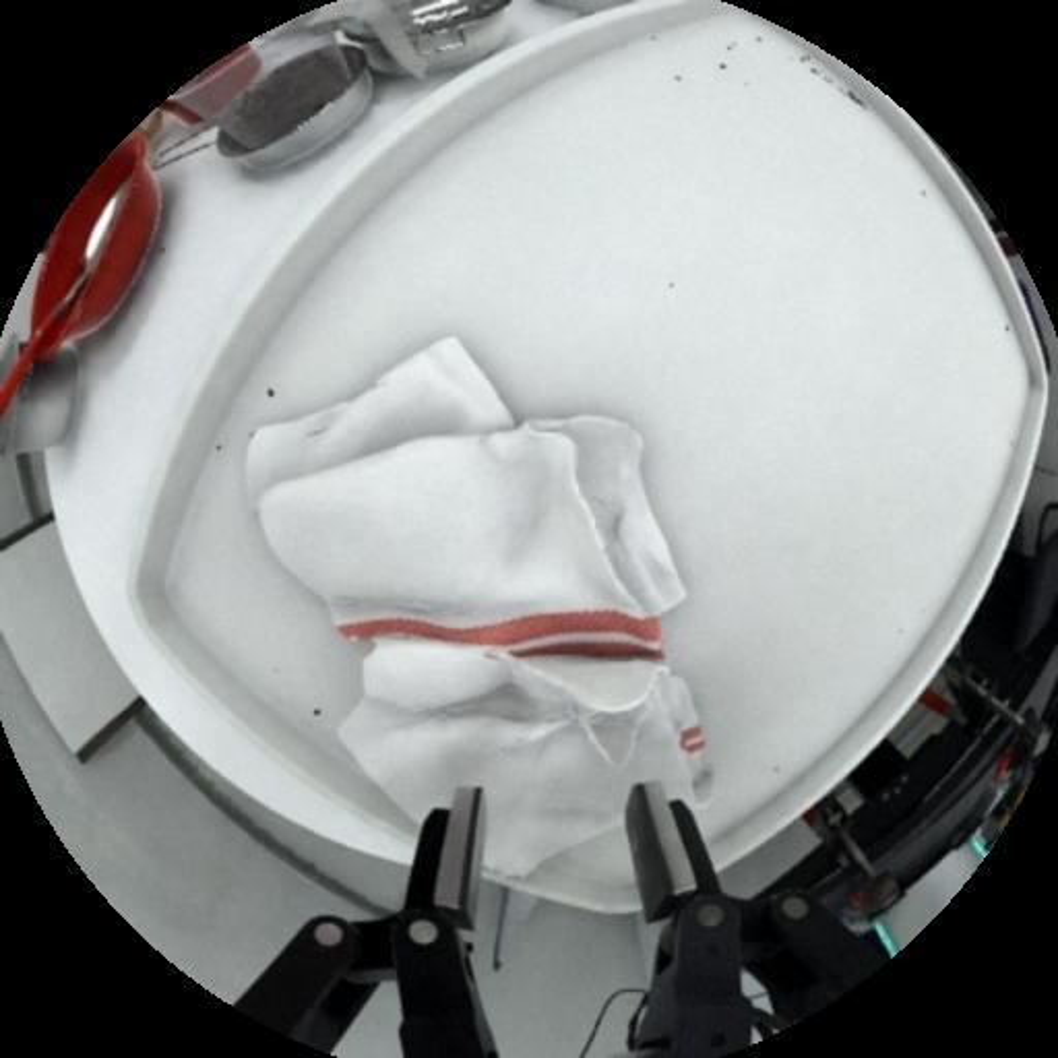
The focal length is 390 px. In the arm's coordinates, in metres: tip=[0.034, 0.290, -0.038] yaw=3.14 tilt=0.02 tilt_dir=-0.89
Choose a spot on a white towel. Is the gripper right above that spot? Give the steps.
White towel: at (375, 501)
Where the gripper would land: (552, 702)
Gap right in the picture: about -0.063 m
Gap up in the picture: about 0.074 m
Picture right, in the arm's axes = (cos(yaw), sin(yaw)) = (cos(3.14), sin(3.14)) = (-1.000, 0.002)
Picture up, in the arm's axes = (-sin(yaw), cos(yaw)) = (-0.002, -1.000)
Move = gap right * picture right + gap up * picture up = -0.063 * (-1.000, 0.002) + 0.074 * (-0.002, -1.000) = (0.063, -0.074) m
New position = tip + move = (0.034, 0.290) + (0.063, -0.074) = (0.097, 0.216) m
Distance to move = sqrt(0.063^2 + (-0.074)^2) = 0.097 m
Lined up (within 0.02 m)? 0.097 >= 0.02, so no
